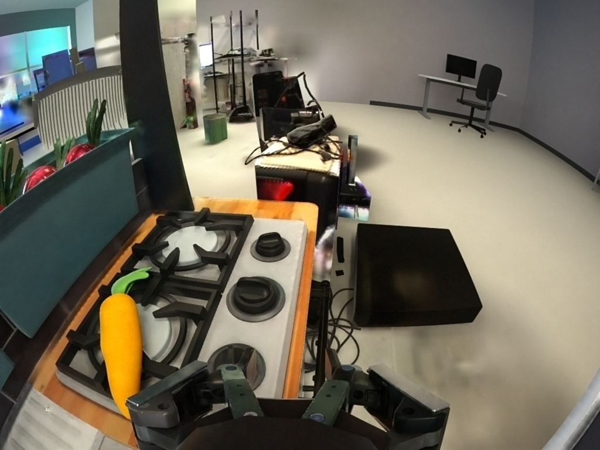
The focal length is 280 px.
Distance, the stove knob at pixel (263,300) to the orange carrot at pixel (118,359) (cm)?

14.0

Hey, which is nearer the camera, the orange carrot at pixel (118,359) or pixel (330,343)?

orange carrot at pixel (118,359)

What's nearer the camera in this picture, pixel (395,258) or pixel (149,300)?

pixel (149,300)

